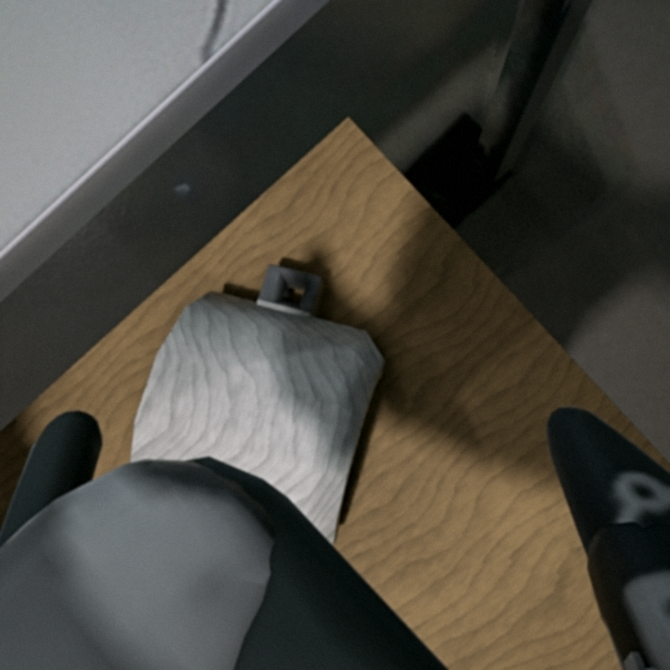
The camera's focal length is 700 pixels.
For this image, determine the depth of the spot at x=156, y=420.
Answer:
around 21.6 centimeters
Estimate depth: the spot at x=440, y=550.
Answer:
around 25.0 centimeters
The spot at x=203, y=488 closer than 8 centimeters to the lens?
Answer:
yes
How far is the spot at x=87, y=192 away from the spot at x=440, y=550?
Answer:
around 16.7 centimeters
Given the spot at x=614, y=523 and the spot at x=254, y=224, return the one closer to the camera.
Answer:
the spot at x=614, y=523
